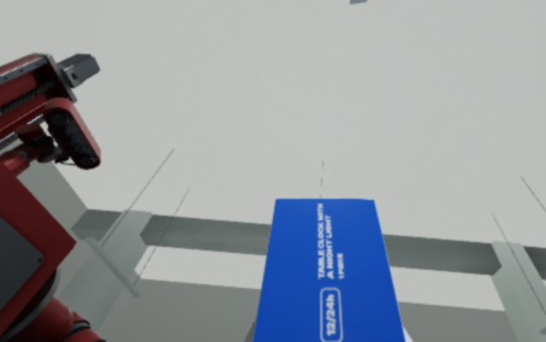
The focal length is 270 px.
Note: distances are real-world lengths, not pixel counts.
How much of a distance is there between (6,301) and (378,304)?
60.5 centimetres

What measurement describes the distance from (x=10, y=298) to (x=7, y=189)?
0.17 metres

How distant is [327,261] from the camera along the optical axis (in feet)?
0.52

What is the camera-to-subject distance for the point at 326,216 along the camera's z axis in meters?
0.18

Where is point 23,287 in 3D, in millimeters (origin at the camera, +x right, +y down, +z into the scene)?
(-390, 186, 548)

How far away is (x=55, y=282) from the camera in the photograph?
61.5 cm

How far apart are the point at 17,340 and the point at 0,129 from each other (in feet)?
1.53

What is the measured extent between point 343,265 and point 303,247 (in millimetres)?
26

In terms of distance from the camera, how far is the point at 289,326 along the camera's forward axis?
0.451 ft

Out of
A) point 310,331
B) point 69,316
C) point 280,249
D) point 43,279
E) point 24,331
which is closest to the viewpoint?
point 310,331

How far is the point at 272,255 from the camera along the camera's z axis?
0.17 metres

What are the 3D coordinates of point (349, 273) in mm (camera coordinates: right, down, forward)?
(46, 57, 151)

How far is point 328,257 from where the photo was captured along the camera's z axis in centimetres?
16.0

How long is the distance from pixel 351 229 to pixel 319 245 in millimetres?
24

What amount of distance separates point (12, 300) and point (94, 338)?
0.808 feet

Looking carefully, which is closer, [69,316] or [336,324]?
[336,324]

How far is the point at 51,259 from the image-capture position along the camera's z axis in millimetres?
587

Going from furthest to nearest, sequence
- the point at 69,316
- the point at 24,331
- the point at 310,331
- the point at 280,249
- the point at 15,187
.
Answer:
the point at 69,316
the point at 24,331
the point at 15,187
the point at 280,249
the point at 310,331

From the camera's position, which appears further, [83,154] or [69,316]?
[69,316]

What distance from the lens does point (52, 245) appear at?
23.02 inches

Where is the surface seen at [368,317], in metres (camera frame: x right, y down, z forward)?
(0.050, 0.072, 0.133)

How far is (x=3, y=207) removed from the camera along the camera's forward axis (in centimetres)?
49.7

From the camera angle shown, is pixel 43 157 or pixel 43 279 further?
pixel 43 157
